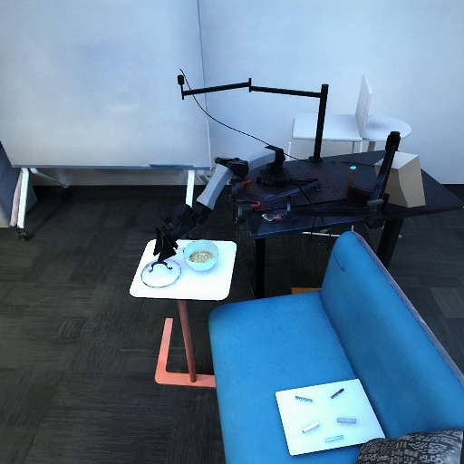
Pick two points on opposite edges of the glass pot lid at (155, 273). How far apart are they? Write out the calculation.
Physical size ~ 16.6 cm
Edge pixels: (141, 273), (181, 273)
Size in the image = 181 - 141 = 40 px
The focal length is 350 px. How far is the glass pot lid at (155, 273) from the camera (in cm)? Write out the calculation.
Distance = focal length * physical size / size in the image = 350 * 16.6 / 40 = 145.3 cm
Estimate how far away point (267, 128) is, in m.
2.889
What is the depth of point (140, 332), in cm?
198.8
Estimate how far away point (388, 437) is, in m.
1.085
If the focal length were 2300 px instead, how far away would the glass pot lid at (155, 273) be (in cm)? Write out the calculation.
Distance = focal length * physical size / size in the image = 2300 * 16.6 / 40 = 954.5 cm
